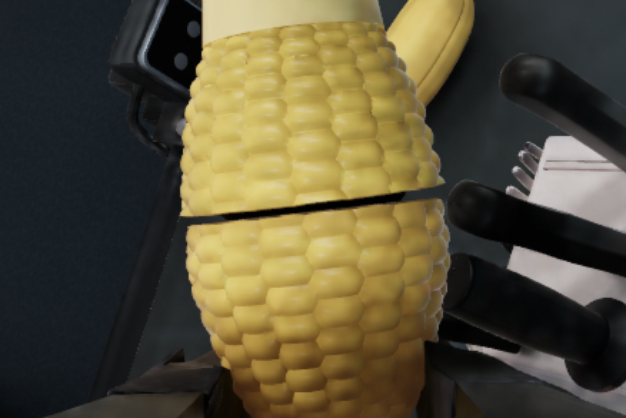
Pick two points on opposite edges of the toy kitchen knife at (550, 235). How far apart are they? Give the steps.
Physical size ≈ 1.1 cm
Edges: (545, 254), (559, 210)
Apparent size = √((559 - 545)² + (254 - 210)²) = 46 px
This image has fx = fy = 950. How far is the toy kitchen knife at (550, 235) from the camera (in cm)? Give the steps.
Distance = focal length × physical size / apparent size = 950 × 1.1 / 46 = 22.7 cm
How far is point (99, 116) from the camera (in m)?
0.818
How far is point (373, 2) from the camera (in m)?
0.141
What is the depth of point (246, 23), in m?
0.133
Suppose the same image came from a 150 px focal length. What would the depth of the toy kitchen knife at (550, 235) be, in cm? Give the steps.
Distance = focal length × physical size / apparent size = 150 × 1.1 / 46 = 3.6 cm
